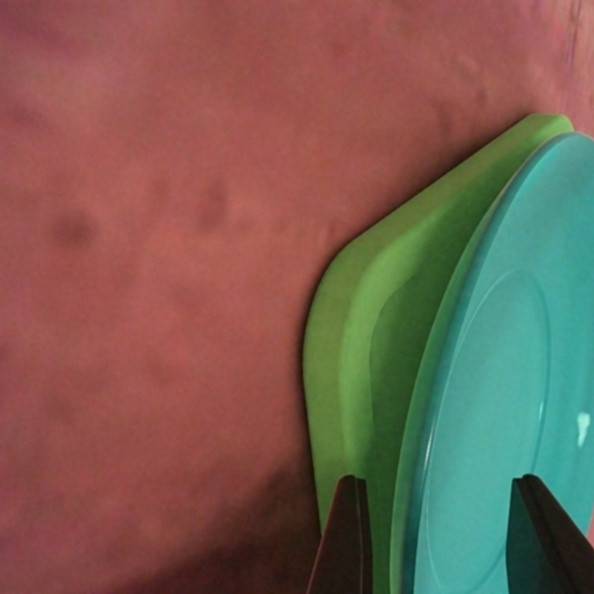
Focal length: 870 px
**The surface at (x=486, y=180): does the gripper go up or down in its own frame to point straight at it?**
The gripper should go up.

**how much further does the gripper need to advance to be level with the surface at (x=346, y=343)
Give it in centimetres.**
About 0.5 cm, forward only.

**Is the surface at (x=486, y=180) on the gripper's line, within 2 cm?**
no

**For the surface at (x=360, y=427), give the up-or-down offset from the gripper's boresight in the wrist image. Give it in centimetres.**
Shift 0.8 cm up to line up.

